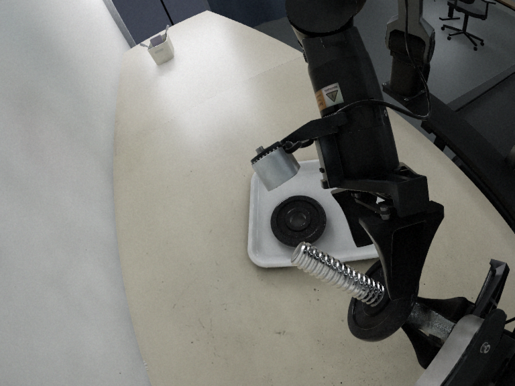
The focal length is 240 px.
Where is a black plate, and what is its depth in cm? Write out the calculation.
Position in the image: (287, 214)
Opposite edges: (270, 226), (325, 215)
Size in pixels = sqrt((325 - 270)**2 + (226 - 215)**2) = 56 px
Physical size ~ 9.1 cm
Distance = focal length * physical size / size in pixels = 240 * 9.1 / 56 = 39.0 cm
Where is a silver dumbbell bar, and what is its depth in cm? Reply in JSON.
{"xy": [345, 276], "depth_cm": 19.7}
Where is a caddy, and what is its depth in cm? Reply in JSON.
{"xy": [164, 55], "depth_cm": 95.0}
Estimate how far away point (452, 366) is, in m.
0.083
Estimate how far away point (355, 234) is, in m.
0.255
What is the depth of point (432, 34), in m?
0.296
